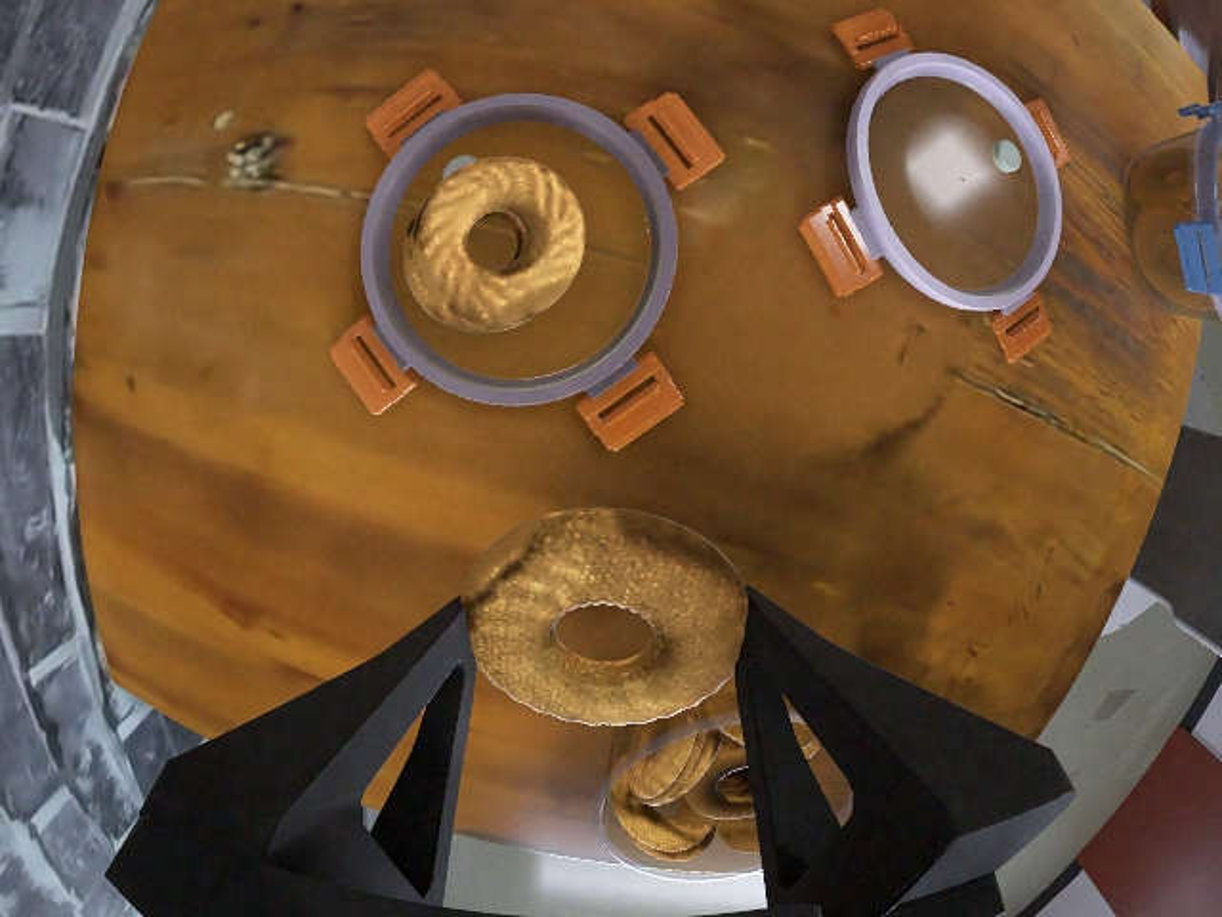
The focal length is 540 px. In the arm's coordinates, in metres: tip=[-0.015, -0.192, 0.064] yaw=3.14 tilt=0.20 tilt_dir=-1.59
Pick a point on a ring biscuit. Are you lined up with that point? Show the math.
Ring biscuit: at (715, 742)
Going straight down, the gripper lands at: (603, 479)
Error right in the picture ≈ 0.045 m
Error up in the picture ≈ -0.097 m
Picture right, in the arm's axes = (cos(yaw), sin(yaw)) = (cos(3.14), sin(3.14)) = (-1.000, 0.002)
Picture up, in the arm's axes = (-sin(yaw), cos(yaw)) = (-0.002, -1.000)
Move = error right × picture right + error up × picture up = 0.045 × (-1.000, 0.002) + (-0.097) × (-0.002, -1.000) = (-0.045, 0.097) m
New position = tip + move = (-0.015, -0.192) + (-0.045, 0.097) = (-0.060, -0.095) m
Length of the move = √((-0.045)² + 0.097²) = 0.107 m
Lined up (within 0.02 m)? 0.107 ≥ 0.02, so no
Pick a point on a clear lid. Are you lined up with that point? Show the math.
Clear lid: at (959, 218)
Going straight down, the gripper lands at: (603, 479)
Error right in the picture ≈ 0.151 m
Error up in the picture ≈ 0.117 m
Picture right, in the arm's axes = (cos(yaw), sin(yaw)) = (cos(3.14), sin(3.14)) = (-1.000, 0.002)
Picture up, in the arm's axes = (-sin(yaw), cos(yaw)) = (-0.002, -1.000)
Move = error right × picture right + error up × picture up = 0.151 × (-1.000, 0.002) + 0.117 × (-0.002, -1.000) = (-0.151, -0.117) m
New position = tip + move = (-0.015, -0.192) + (-0.151, -0.117) = (-0.166, -0.309) m
Length of the move = √((-0.151)² + (-0.117)²) = 0.191 m
Lined up (within 0.02 m)? 0.191 ≥ 0.02, so no
